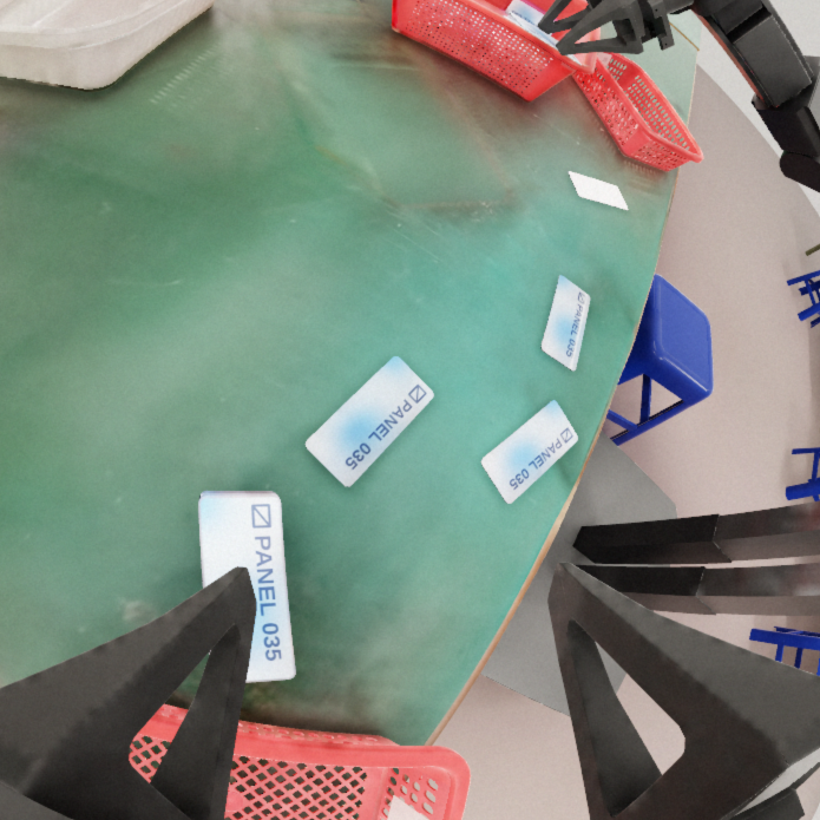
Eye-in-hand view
### what sideways move puts the gripper in line with the white-blue panel at x=520, y=468?
Options: right 0.083 meters | left 0.083 meters
right 0.083 meters

### Operator check: the spot at x=503, y=387 left or right of TCP?
Options: left | right
right

### Which way to the spot at x=4, y=157 from the tool tip, left or right?
Options: right | left
left

### Looking at the wrist camera feed, what's the up/down separation between the spot at x=4, y=157 and the gripper's pointing line?
Options: down 0.182 meters | up 0.182 meters
up 0.182 meters

